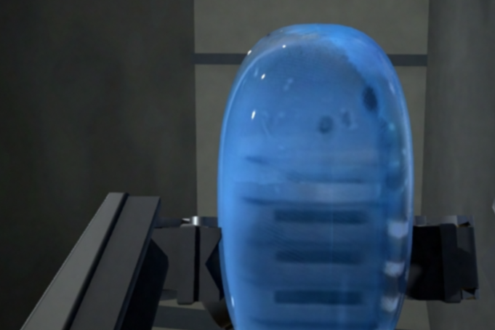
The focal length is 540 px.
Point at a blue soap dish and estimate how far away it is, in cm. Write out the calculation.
Position in the image: (339, 298)
Edge pixels: (217, 206), (413, 206)
Size in the image = 413 - 217 = 196 px
Actual size ~ 5.7 cm
Distance = focal length * actual size / size in the image = 540 * 5.7 / 196 = 15.7 cm
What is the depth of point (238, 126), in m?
0.150
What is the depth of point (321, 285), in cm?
15.1
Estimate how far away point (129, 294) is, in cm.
10.2
